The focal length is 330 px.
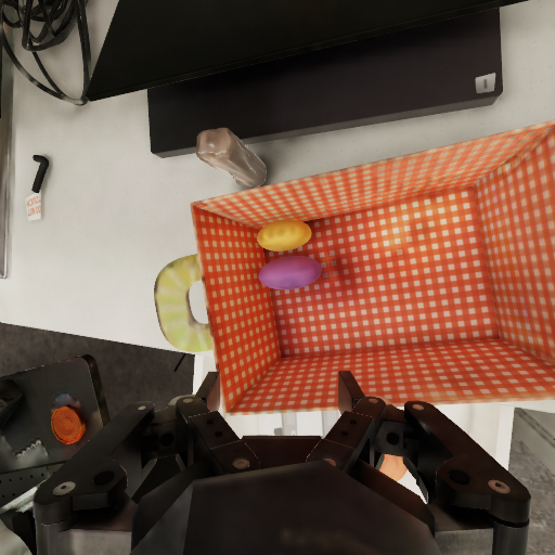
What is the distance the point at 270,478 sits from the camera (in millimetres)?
66

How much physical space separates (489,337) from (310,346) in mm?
168

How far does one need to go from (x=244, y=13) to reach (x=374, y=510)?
13.25 inches

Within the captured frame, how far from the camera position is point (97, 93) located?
0.285 meters

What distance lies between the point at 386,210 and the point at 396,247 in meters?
0.038

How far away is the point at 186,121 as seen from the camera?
36.3cm

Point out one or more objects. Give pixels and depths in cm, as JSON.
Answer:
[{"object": "paper tag", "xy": [34, 211], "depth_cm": 44.4}, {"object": "black bent rod", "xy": [43, 160], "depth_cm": 43.0}, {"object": "black cable coil", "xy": [73, 12], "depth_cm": 41.4}, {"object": "plush plum", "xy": [297, 278], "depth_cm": 30.2}, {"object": "plastic package", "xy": [247, 171], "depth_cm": 30.8}, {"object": "plush lemon", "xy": [276, 240], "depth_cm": 30.8}]

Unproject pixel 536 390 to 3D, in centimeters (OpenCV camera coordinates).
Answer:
(17.3, 7.6, 22.0)

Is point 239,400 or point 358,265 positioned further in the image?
point 358,265

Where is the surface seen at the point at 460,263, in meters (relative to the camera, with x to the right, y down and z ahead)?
(0.172, -0.013, 0.309)

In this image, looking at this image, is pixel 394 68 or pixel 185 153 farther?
pixel 185 153

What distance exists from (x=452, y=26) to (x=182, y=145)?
0.923 ft

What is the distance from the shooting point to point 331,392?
0.267 meters

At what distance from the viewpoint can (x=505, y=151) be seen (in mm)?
239

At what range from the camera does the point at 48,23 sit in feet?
1.305

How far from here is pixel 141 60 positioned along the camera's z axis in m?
0.286

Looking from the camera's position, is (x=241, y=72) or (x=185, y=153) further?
(x=185, y=153)

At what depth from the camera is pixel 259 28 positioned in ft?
0.844
